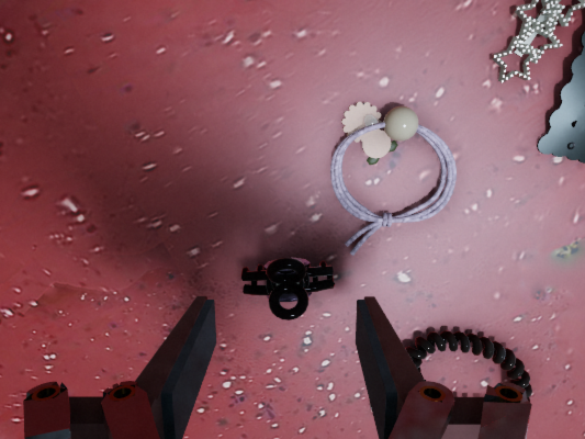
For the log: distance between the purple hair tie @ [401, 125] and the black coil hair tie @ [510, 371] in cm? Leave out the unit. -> 13.3
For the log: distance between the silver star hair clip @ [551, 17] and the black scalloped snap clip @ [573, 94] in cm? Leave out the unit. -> 3.3
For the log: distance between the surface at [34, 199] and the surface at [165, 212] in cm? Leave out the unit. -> 6.0
